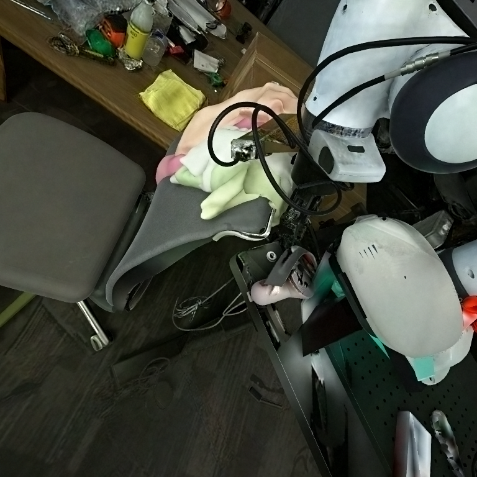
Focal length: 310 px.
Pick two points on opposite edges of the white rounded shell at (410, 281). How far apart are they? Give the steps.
Physical span ≈ 13.7 cm
Edges: (362, 327), (438, 256)
Span in pixels = √((438 − 362)² + (327 − 256)²) = 104 px
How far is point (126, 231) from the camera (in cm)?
93.2
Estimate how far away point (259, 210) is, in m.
0.493
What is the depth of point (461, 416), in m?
0.631
